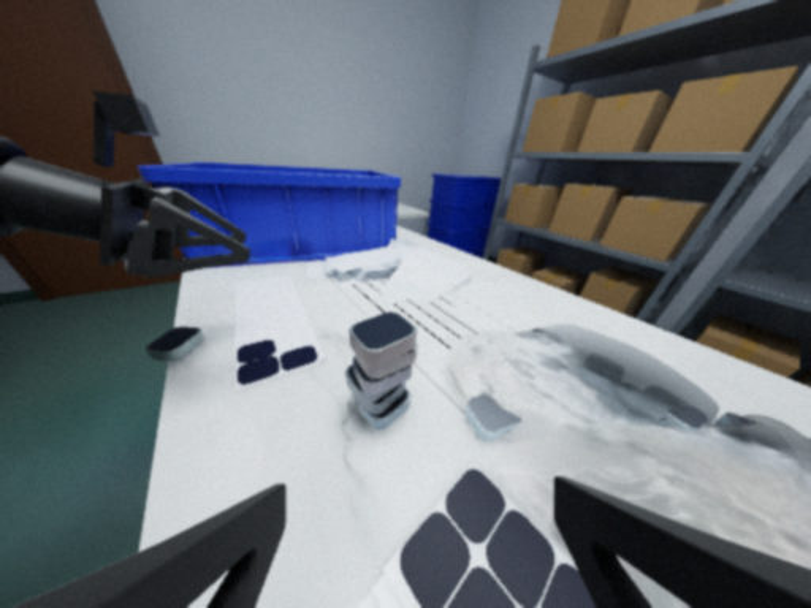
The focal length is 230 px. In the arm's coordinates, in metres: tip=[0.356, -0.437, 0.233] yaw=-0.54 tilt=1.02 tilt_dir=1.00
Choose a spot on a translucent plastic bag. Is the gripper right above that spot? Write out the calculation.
Translucent plastic bag: pixel (615, 391)
Where the gripper would land: (397, 606)
Error right in the image ≈ 0.271 m
Error up in the image ≈ 0.166 m
Image right, in the arm's axes = (cos(yaw), sin(yaw)) = (cos(-0.54), sin(-0.54)) = (0.858, -0.514)
Image up, in the arm's axes = (-sin(yaw), cos(yaw)) = (0.514, 0.858)
Move = error right × image right + error up × image up = 0.271 × (0.858, -0.514) + 0.166 × (0.514, 0.858) = (0.318, 0.003) m
Target = tip + move = (0.356, -0.437) + (0.318, 0.003) = (0.674, -0.434) m
Distance to move = √(0.318² + 0.003²) = 0.318 m
Lined up (within 0.02 m)? 0.318 ≥ 0.02, so no
